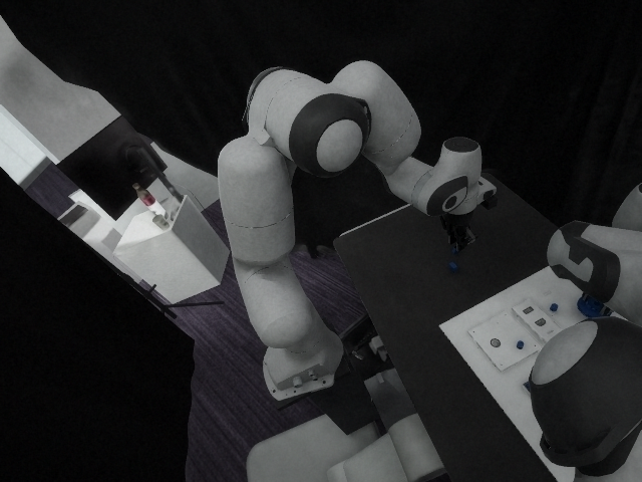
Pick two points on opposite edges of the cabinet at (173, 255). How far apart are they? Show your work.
True span ≈ 60.7 cm
Edges: (141, 213), (201, 292)
Apparent span = √((201 − 141)² + (292 − 213)²) = 99 px
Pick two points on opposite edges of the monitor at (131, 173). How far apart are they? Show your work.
True span ≈ 41.3 cm
Edges: (100, 207), (154, 149)
Apparent span = √((154 − 100)² + (207 − 149)²) = 79 px
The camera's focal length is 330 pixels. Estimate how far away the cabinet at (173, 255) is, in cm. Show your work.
Distance = focal length × true span / apparent span = 330 × 60.7 / 99 = 202.3 cm
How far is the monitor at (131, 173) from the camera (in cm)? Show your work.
Distance = focal length × true span / apparent span = 330 × 41.3 / 79 = 172.5 cm
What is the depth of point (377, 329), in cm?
90.4
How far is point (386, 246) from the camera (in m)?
1.08
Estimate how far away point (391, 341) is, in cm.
87.2
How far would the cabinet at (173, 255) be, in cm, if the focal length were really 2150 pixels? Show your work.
Distance = focal length × true span / apparent span = 2150 × 60.7 / 99 = 1318.2 cm
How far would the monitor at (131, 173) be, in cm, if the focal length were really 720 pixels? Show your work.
Distance = focal length × true span / apparent span = 720 × 41.3 / 79 = 376.4 cm
